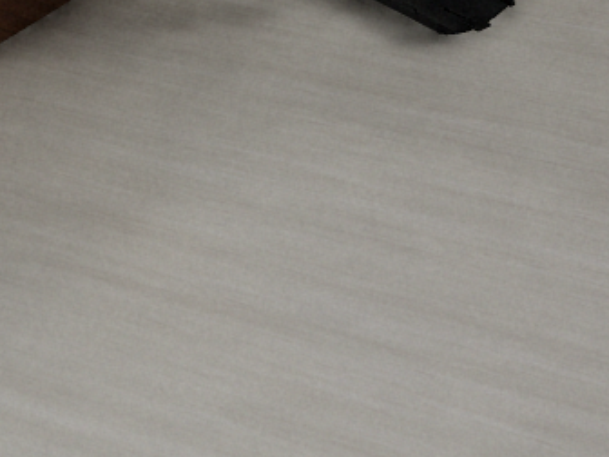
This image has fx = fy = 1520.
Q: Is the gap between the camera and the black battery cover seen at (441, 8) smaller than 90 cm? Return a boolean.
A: True
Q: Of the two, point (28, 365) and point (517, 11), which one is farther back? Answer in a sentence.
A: Point (517, 11) is the farther one.
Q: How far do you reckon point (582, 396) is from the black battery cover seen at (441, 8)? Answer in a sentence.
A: The distance is about 18.5 cm.
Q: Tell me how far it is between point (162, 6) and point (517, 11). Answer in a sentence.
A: It's about 12.0 cm.
